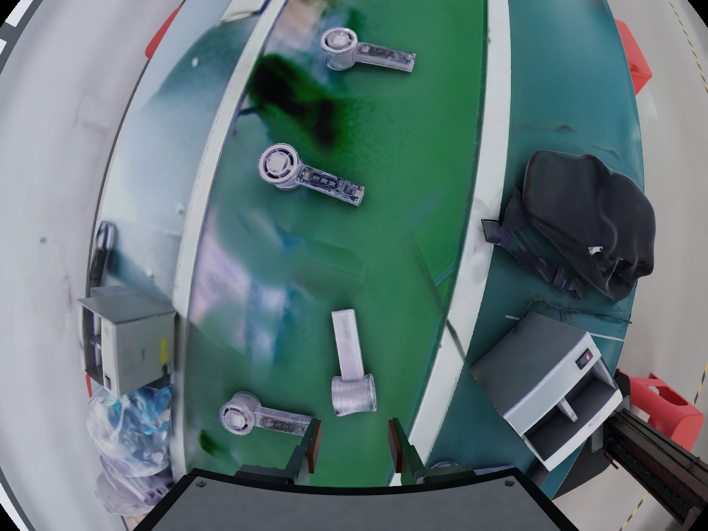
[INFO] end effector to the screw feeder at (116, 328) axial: 0.121 m
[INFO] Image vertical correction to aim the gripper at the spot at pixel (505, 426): down
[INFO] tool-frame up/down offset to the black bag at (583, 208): up: 0.197 m
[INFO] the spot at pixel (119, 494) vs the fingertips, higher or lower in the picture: lower
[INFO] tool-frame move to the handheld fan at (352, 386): left: 0.003 m, down: 0.033 m, forward: 0.187 m
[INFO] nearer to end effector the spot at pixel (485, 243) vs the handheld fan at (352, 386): the handheld fan at (352, 386)
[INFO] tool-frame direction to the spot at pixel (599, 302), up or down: up
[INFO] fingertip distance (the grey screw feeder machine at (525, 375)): 0.194 m
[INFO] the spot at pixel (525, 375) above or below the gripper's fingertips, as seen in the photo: above
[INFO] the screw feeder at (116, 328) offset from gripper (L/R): left: 0.329 m
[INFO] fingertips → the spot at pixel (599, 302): 0.427 m
